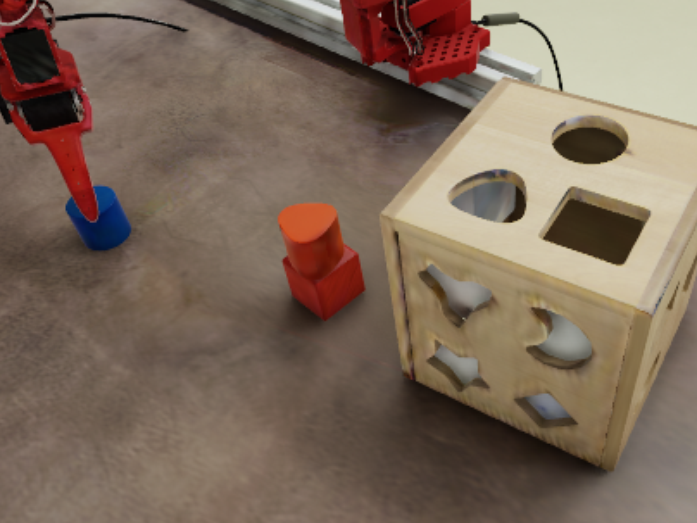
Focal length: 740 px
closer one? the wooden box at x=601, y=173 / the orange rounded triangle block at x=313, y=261 wooden box
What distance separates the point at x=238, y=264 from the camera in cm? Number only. 55.3
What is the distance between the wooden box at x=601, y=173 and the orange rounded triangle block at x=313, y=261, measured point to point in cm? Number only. 18.7
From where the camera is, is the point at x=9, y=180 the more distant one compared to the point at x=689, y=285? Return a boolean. true
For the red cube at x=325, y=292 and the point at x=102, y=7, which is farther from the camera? point at x=102, y=7
